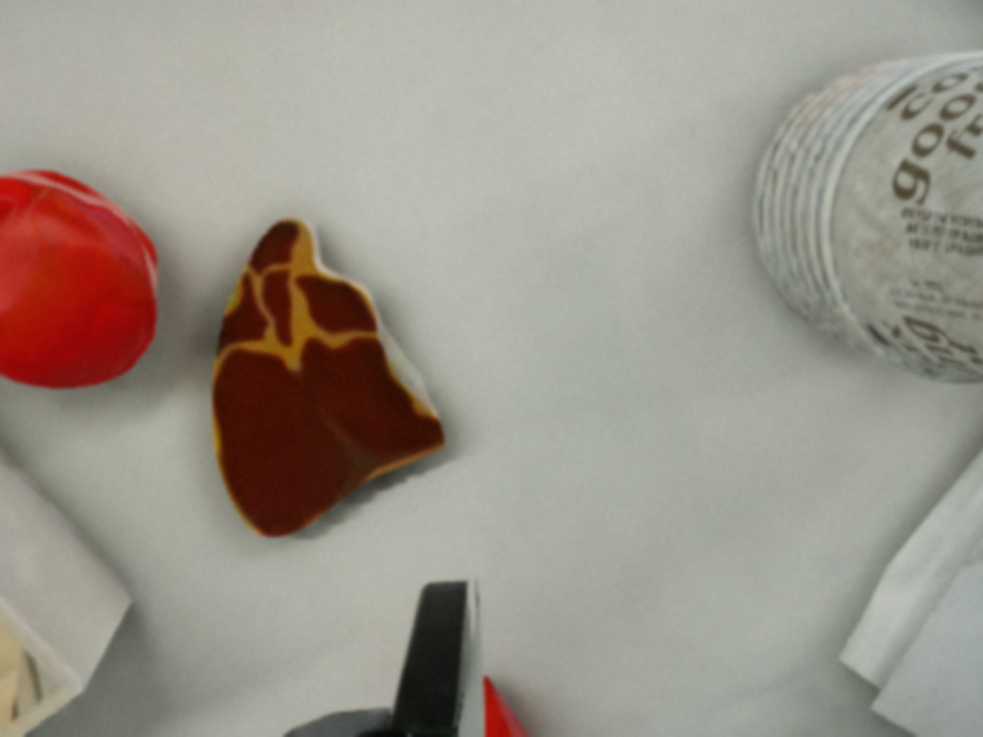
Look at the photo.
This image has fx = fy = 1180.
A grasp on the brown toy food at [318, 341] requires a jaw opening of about 0.056 meters.
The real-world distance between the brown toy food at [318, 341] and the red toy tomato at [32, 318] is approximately 0.078 meters.
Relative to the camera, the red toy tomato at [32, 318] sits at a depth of 0.294 meters.
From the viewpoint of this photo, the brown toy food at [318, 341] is 0.344 meters away.
